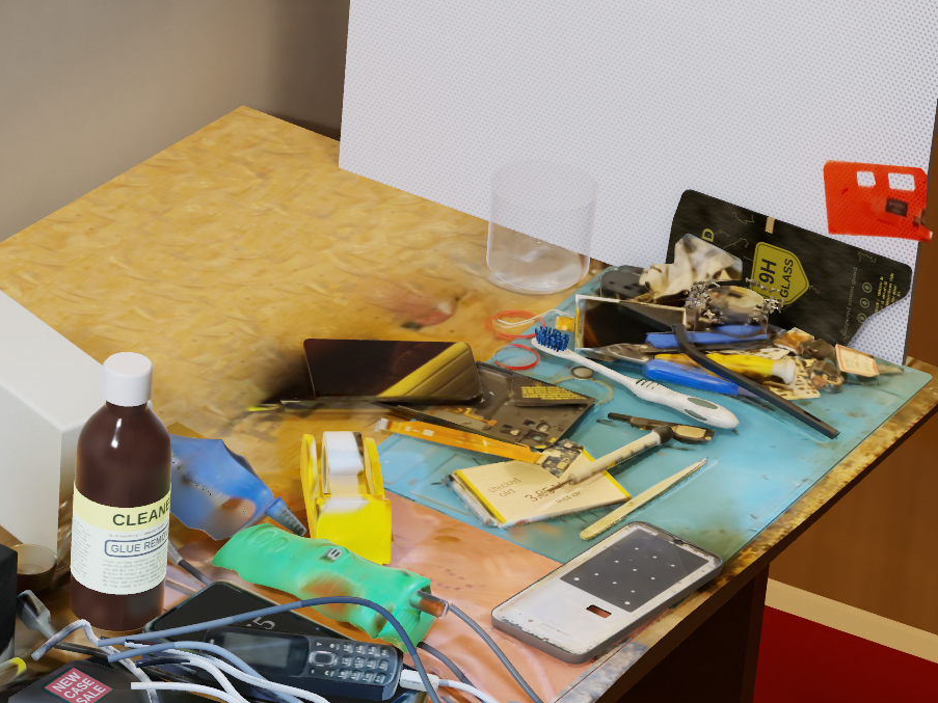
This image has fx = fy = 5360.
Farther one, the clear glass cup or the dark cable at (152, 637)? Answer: The clear glass cup.
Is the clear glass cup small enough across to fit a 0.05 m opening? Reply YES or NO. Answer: NO.
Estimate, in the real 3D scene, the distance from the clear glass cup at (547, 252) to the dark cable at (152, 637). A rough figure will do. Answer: Approximately 0.6 m.
